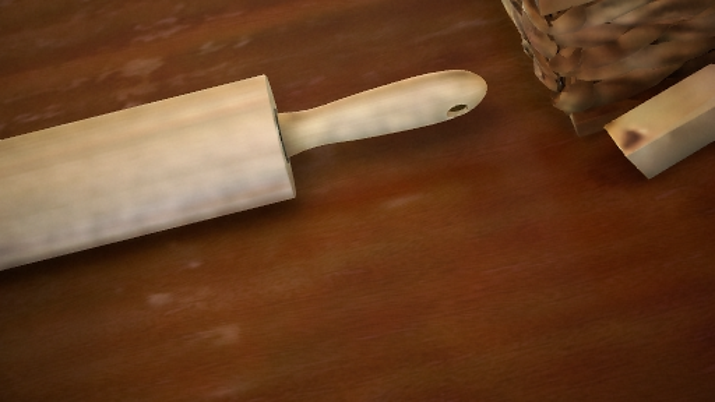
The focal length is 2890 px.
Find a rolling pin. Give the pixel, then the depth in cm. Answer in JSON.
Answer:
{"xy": [235, 158], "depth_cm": 128.1}

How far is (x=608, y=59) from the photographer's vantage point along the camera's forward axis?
128.7cm

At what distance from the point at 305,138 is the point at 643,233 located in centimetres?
15.8

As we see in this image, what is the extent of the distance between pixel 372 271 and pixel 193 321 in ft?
0.27

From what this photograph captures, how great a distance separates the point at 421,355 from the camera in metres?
1.24

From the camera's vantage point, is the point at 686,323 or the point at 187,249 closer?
the point at 686,323

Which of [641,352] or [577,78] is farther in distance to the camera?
[577,78]

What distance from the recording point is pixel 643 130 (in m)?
1.28

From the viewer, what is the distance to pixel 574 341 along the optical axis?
4.027 ft

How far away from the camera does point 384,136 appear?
1338 mm

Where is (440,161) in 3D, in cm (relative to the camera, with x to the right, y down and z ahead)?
(3.8, -1.8, 131.9)

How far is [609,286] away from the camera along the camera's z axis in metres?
1.25

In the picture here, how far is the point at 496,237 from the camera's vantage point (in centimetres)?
127.9

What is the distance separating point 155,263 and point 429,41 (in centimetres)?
17.7

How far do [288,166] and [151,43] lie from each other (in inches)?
5.67

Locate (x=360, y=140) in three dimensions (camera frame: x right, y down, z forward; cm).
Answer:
(0.2, -2.8, 133.9)

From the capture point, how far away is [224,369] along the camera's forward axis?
49.40 inches
